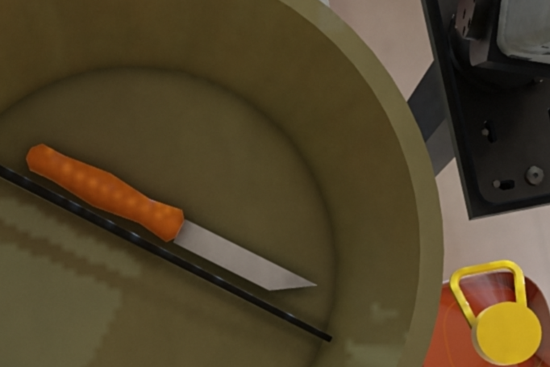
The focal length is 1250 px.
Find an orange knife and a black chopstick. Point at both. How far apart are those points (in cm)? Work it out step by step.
Orange knife: pixel (100, 194), depth ≈ 75.8 cm
Black chopstick: pixel (179, 261), depth ≈ 75.2 cm
Gap across the image ≈ 6.3 cm
Depth gap = 75.8 - 75.2 = 0.6 cm
Straight-line distance = sqrt(gap across the image^2 + depth gap^2) = sqrt(6.3^2 + 0.6^2) = 6.3 cm
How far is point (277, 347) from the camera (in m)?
0.768
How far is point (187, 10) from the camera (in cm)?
73.0
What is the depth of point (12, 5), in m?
0.709
